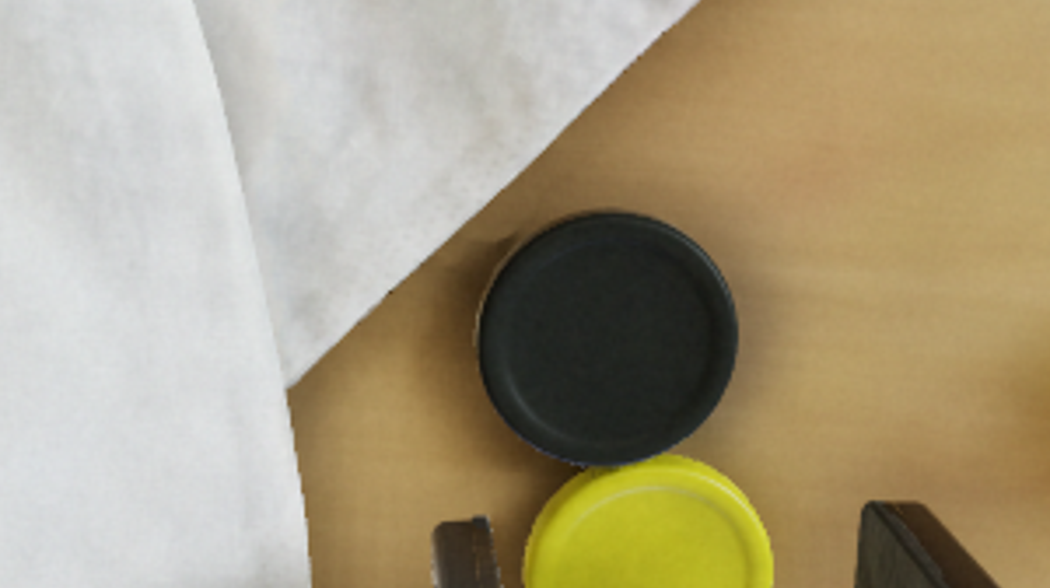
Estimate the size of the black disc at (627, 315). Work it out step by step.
Real size ≈ 3.1 cm
Opposite edges: (513, 430), (698, 245)
Size in the image = sqrt((698 - 513)^2 + (430 - 245)^2) = 262 px
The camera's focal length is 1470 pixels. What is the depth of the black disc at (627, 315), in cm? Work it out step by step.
Distance from the camera = focal length * real size / size in the image = 1470 * 3.1 / 262 = 17.4 cm
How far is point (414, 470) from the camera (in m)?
0.187
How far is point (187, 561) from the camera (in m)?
0.171
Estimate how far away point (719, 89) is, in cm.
17.3
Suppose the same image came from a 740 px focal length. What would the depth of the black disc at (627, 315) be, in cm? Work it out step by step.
Distance from the camera = focal length * real size / size in the image = 740 * 3.1 / 262 = 8.8 cm
